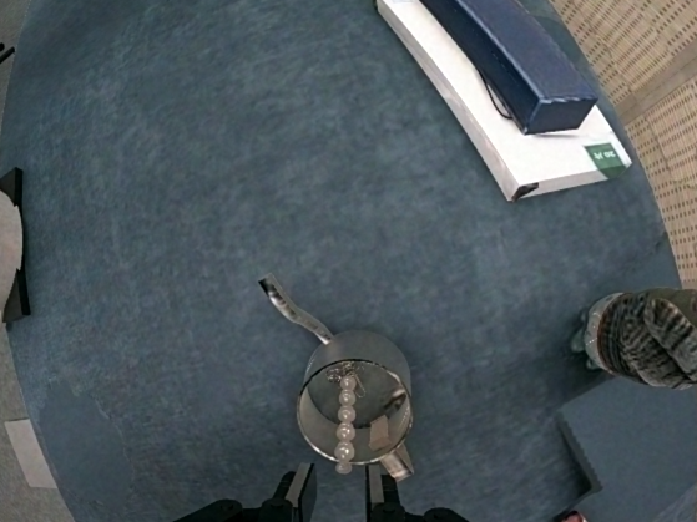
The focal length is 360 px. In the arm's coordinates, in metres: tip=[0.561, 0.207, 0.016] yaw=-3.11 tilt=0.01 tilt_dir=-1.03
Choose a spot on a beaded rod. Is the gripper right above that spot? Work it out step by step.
Beaded rod: pixel (343, 466)
Where the gripper would land: (341, 469)
Error right in the picture ~ 0.001 m
Error up in the picture ~ 0.002 m
Picture right, in the arm's axes = (cos(yaw), sin(yaw)) = (cos(-3.11), sin(-3.11)) = (-1.000, -0.032)
Picture up, in the arm's axes = (-sin(yaw), cos(yaw)) = (0.032, -1.000)
Move = error right * picture right + error up * picture up = 0.001 * (-1.000, -0.032) + 0.002 * (0.032, -1.000) = (-0.001, -0.002) m
Target = tip + move = (0.561, 0.207) + (-0.001, -0.002) = (0.560, 0.205) m
Length of the move = sqrt((-0.001)**2 + (-0.002)**2) = 0.002 m
Lined up (within 0.02 m)? 0.002 < 0.02, so yes
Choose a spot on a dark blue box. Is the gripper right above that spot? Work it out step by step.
Dark blue box: pixel (567, 121)
Where the gripper would land: (341, 469)
Error right in the picture ~ 0.176 m
Error up in the picture ~ 0.224 m
Picture right, in the arm's axes = (cos(yaw), sin(yaw)) = (cos(-3.11), sin(-3.11)) = (-1.000, -0.032)
Picture up, in the arm's axes = (-sin(yaw), cos(yaw)) = (0.032, -1.000)
Move = error right * picture right + error up * picture up = 0.176 * (-1.000, -0.032) + 0.224 * (0.032, -1.000) = (-0.169, -0.230) m
Target = tip + move = (0.561, 0.207) + (-0.169, -0.230) = (0.392, -0.023) m
Length of the move = sqrt((-0.169)**2 + (-0.230)**2) = 0.285 m
Lined up (within 0.02 m)? 0.285 >= 0.02, so no
